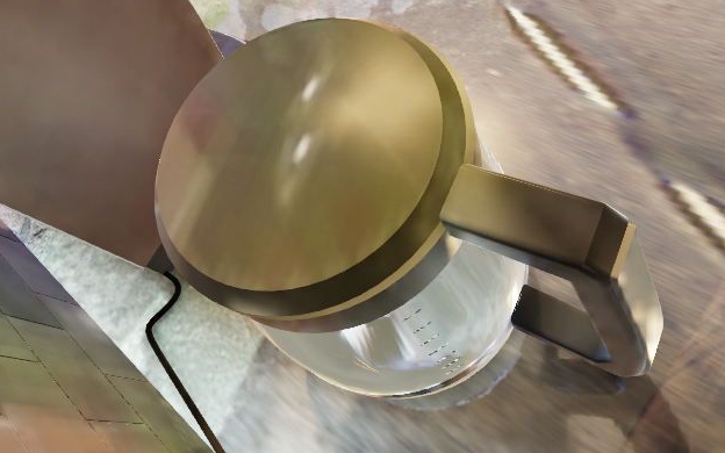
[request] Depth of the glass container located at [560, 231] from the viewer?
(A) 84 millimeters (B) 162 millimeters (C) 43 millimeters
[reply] (B) 162 millimeters
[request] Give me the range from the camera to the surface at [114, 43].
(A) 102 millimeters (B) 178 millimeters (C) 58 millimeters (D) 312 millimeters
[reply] (D) 312 millimeters
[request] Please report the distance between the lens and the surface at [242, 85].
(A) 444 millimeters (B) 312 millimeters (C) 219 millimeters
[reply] (C) 219 millimeters
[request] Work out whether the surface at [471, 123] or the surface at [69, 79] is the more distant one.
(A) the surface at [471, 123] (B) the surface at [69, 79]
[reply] (B) the surface at [69, 79]
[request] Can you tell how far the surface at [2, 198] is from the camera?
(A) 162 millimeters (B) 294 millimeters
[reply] (B) 294 millimeters
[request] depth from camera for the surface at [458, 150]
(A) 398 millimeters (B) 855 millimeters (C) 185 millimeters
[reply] (C) 185 millimeters
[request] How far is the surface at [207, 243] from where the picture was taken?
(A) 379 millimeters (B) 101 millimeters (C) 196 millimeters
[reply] (C) 196 millimeters
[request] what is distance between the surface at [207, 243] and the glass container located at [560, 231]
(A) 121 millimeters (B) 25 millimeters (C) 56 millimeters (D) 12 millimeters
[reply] (A) 121 millimeters
